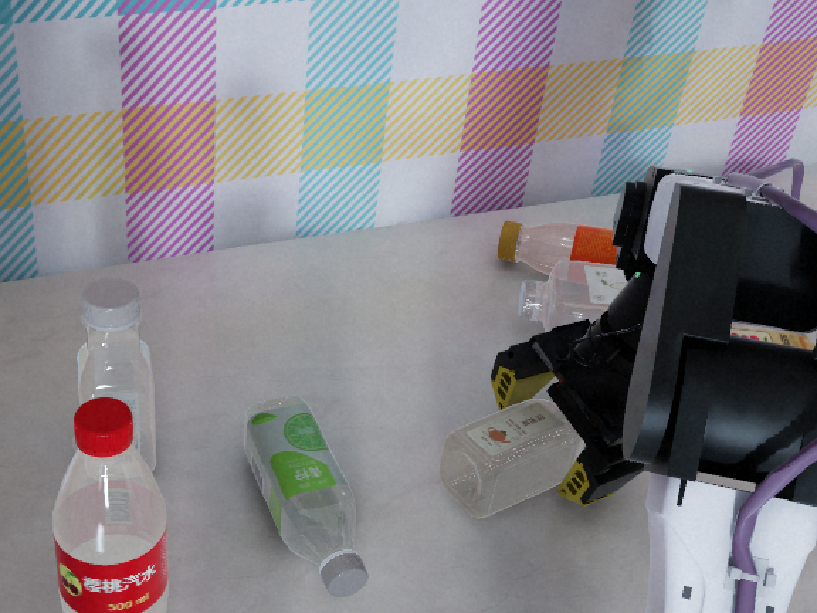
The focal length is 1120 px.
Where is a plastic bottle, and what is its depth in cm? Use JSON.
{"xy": [324, 532], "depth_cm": 77.8}
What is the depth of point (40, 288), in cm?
105.3
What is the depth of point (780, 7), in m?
1.19
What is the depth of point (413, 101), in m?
1.10
